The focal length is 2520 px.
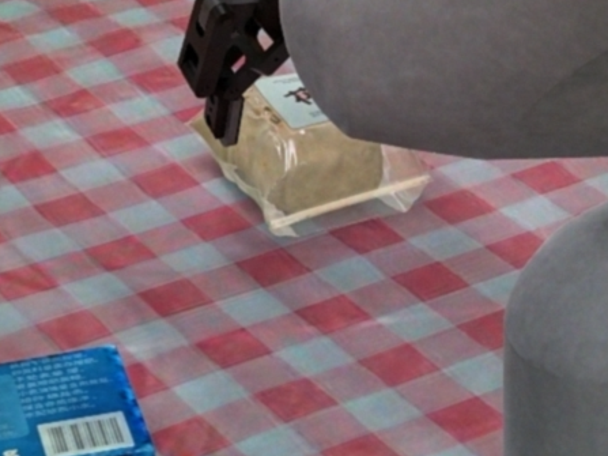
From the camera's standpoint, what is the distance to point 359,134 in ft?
2.678

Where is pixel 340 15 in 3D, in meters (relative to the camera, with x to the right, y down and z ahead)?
(0.011, -0.066, 0.784)

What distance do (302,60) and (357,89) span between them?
0.025 meters

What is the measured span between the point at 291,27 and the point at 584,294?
138mm

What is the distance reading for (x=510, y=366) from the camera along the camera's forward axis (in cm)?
87.9

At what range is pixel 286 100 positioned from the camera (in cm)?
141.3

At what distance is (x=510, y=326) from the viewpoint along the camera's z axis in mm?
877

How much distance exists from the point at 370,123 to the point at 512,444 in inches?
5.88

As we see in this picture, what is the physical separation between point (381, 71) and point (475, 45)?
0.037 metres

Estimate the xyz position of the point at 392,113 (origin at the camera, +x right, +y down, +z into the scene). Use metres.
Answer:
(0.028, -0.036, 0.798)

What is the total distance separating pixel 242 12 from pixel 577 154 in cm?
52.5

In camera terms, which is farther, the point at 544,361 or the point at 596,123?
the point at 544,361

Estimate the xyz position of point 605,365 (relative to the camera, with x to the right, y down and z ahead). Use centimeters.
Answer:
(10.1, 4.6, 83.8)

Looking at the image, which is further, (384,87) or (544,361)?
(544,361)

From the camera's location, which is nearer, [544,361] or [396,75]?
[396,75]

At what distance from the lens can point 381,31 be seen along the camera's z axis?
2.553ft

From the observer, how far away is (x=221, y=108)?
1.362m

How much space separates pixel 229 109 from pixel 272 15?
68 millimetres

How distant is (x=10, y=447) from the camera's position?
1.125 metres

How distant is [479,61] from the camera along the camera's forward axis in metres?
0.766

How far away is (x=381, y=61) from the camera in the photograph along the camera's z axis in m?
0.783
